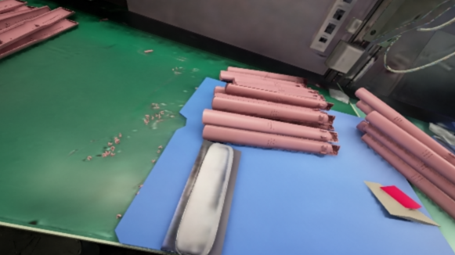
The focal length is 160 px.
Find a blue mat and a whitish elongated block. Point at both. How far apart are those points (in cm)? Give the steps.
Blue mat: at (276, 192), depth ~ 24.8 cm
Whitish elongated block: at (200, 211), depth ~ 19.1 cm
Difference in the image plane ~ 10.6 cm
Depth difference = 24.8 - 19.1 = 5.7 cm
Straight-line distance = sqrt(difference in the image plane**2 + depth difference**2) = sqrt(10.6**2 + 5.7**2) = 12.0 cm
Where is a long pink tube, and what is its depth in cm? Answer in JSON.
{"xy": [259, 127], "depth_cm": 28.8}
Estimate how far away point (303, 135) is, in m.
0.312
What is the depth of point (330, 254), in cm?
21.0
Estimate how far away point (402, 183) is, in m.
0.341
